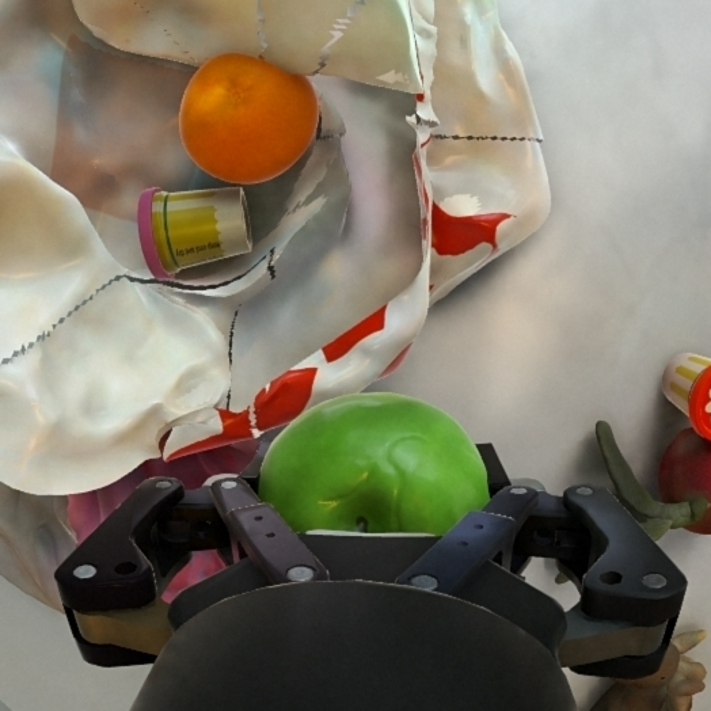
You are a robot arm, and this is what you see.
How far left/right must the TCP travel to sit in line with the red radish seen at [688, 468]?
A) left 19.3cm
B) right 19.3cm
B
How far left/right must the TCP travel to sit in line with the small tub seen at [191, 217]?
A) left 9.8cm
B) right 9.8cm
A
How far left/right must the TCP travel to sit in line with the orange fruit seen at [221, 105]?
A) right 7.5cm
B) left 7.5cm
B
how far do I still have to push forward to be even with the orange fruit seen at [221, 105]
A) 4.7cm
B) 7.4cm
A
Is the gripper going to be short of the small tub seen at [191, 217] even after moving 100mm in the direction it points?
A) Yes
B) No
B
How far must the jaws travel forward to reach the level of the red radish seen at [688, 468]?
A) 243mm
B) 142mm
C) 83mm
C
